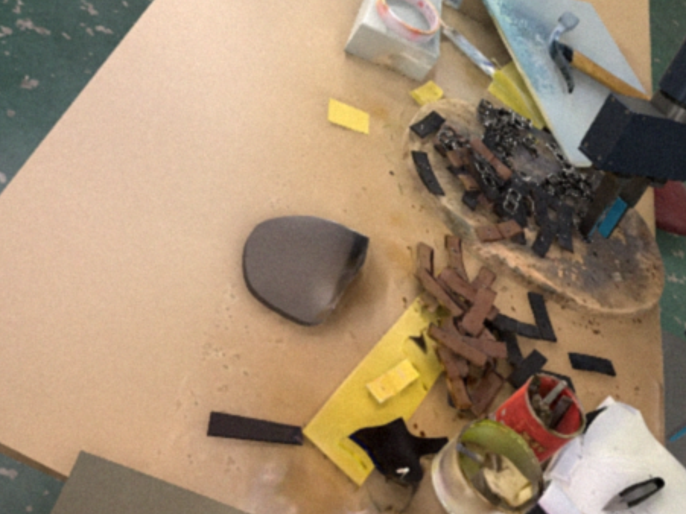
The pale rectangular block at (365, 29) has a depth from the camera of 48.2 inches.
Comparing how far the spot at pixel (551, 60) and the brown strap at (440, 295) are from the camera, the nearer is the brown strap at (440, 295).
The distance between the lens and the long yellow sheet at (405, 335) is 38.8 inches.
Seen from the camera, the spot at pixel (256, 341) lies at a depth of 35.2 inches.
Of the pair the spot at pixel (295, 304) and the spot at pixel (385, 228), the one farther out is the spot at pixel (385, 228).
Comparing the spot at pixel (127, 26) and the spot at pixel (143, 125), the more distant object is the spot at pixel (127, 26).
The distance from the camera to the spot at pixel (250, 12) is 47.5 inches.
The estimated distance from the pale rectangular block at (365, 29) to the brown strap at (440, 295) is 15.0 inches.
